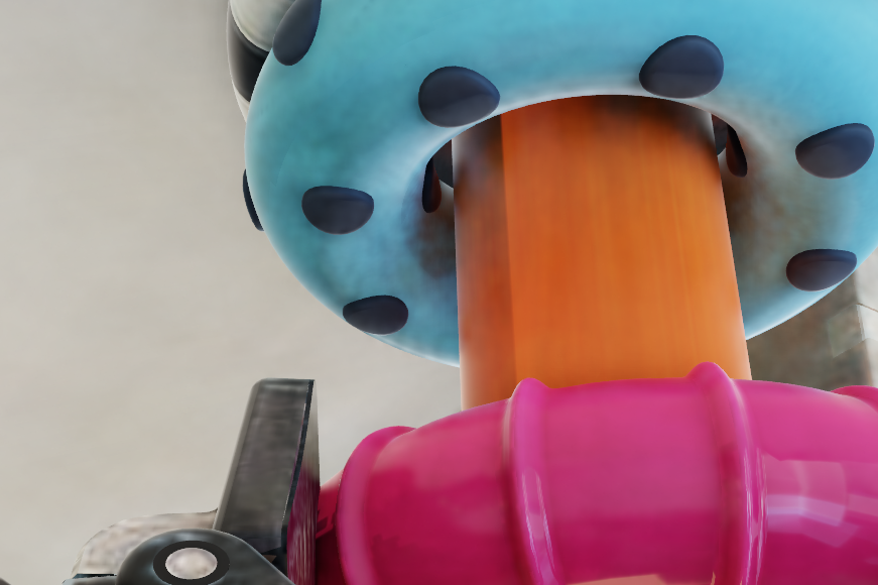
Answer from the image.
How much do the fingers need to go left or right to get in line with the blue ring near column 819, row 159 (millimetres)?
Right 23mm
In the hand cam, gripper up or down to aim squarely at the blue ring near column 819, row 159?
Up
